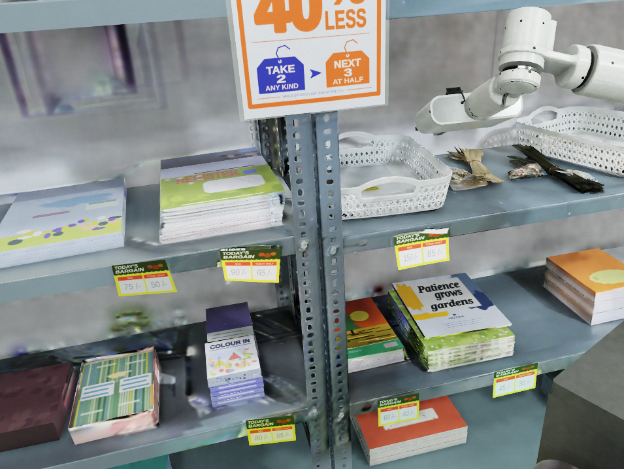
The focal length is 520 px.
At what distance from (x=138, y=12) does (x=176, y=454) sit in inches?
46.32

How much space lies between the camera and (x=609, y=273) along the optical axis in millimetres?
1285

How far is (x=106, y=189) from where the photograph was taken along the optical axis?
106.0 cm

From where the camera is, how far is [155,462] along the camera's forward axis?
132.9cm

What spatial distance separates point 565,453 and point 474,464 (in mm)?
1234

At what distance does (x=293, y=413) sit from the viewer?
1028 millimetres

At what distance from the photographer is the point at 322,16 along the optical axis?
738 millimetres

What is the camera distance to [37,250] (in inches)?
32.72

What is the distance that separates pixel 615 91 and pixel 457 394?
1109 mm

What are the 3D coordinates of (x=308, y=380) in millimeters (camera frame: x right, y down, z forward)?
(-6, 282, 1001)

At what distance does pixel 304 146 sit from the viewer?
2.656 ft

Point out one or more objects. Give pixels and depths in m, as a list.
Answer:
- dark maroon carton (36,399): 1.036 m
- white basket (400,180): 0.913 m

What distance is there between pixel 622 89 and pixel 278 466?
1166 mm

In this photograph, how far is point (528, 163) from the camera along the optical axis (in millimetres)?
1123

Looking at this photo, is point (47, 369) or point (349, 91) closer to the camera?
point (349, 91)

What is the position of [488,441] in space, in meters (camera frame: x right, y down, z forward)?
(0.487, 0.571, 1.426)

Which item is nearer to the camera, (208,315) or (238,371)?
(238,371)
